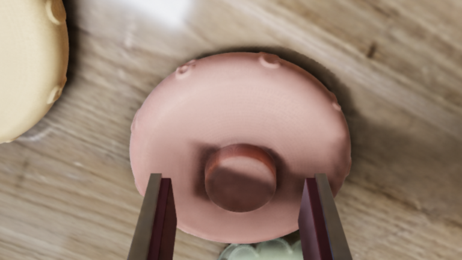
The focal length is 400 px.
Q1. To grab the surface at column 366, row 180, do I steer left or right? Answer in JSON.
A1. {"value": "right"}

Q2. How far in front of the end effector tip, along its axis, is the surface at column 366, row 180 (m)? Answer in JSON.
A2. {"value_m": 0.032}

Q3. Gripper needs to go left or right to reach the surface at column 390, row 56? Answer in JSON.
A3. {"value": "right"}

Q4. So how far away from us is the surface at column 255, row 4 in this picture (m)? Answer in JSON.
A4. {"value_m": 0.137}

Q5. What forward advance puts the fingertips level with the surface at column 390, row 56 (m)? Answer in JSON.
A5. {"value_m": 0.042}

